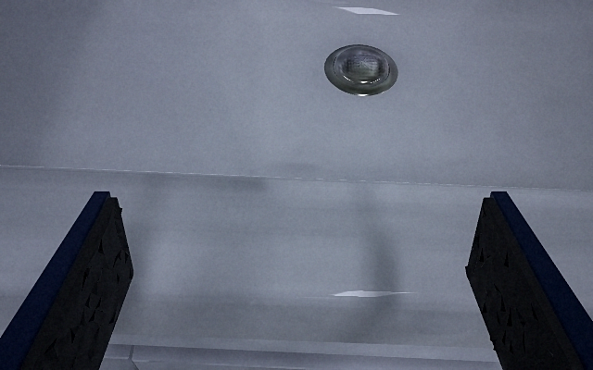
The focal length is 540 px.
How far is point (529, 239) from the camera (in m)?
0.115
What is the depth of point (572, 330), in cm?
9.4
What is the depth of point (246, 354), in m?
0.371
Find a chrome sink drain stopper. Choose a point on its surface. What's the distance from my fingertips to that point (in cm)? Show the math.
Where the fingertips would meet: at (300, 236), depth ≈ 13.7 cm
Chrome sink drain stopper: at (359, 64), depth ≈ 48.7 cm
Forward = object depth - fingertip depth = 48.7 - 13.7 = 35.0 cm
Right of the fingertips ≈ 5.6 cm
Down from the fingertips ≈ -12.2 cm
Total distance = √(forward² + right² + down²) = √(35.0² + 5.6² + (-12.2)²) = 37.5 cm
